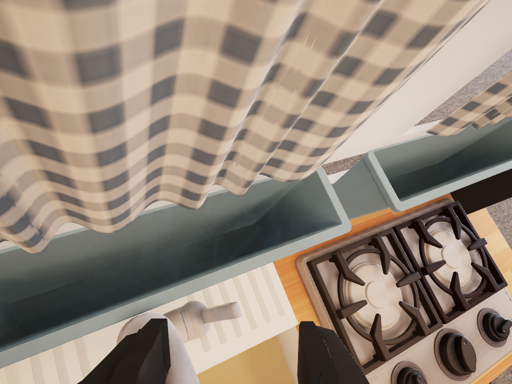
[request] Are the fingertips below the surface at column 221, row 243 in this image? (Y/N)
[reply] Y
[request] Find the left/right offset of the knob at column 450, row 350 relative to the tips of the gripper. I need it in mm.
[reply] right 242
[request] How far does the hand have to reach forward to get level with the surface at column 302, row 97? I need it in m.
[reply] 0.010
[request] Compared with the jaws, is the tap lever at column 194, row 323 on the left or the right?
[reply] left
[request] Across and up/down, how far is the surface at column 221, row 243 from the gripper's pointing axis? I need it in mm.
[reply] left 26 / down 53
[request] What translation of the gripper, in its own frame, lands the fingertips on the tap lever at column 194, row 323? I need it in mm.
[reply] left 46 / down 103 / forward 154
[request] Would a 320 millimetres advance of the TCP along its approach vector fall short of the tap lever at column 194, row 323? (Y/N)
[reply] N
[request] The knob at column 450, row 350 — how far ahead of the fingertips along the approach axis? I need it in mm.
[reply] 237
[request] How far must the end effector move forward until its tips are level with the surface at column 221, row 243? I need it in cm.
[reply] 21.4
